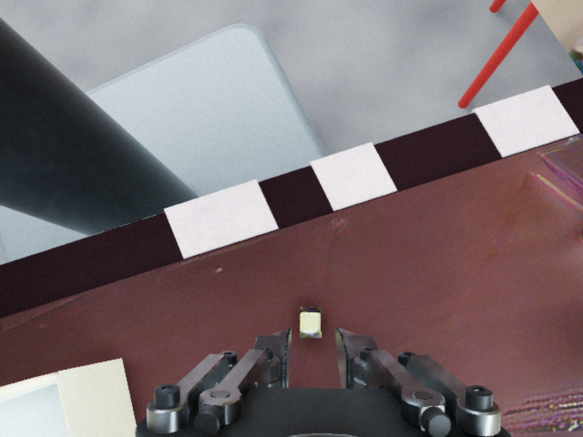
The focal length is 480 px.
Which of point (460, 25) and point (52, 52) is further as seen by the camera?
point (52, 52)

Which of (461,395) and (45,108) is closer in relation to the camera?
(461,395)

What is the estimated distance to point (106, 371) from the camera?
25.2 cm

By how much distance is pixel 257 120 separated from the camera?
0.809 m

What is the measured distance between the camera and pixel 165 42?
1.154 m

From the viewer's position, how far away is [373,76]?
3.549 feet

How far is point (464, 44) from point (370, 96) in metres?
0.241

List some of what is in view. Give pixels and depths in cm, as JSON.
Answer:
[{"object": "small pale yellow block", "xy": [313, 325], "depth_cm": 25.5}]

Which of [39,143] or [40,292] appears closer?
[40,292]

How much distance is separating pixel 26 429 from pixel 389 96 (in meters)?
0.961

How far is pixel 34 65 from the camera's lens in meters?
0.350

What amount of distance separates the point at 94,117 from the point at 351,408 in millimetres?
387

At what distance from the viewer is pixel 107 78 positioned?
45.24 inches

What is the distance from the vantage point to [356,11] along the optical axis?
112.0 centimetres

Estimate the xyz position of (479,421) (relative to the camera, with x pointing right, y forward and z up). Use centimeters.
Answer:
(4.4, 11.4, -4.8)

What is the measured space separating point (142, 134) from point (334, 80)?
472 millimetres

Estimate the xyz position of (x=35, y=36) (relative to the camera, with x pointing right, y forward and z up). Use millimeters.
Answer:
(-634, 1194, 451)

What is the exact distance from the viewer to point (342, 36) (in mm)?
1110
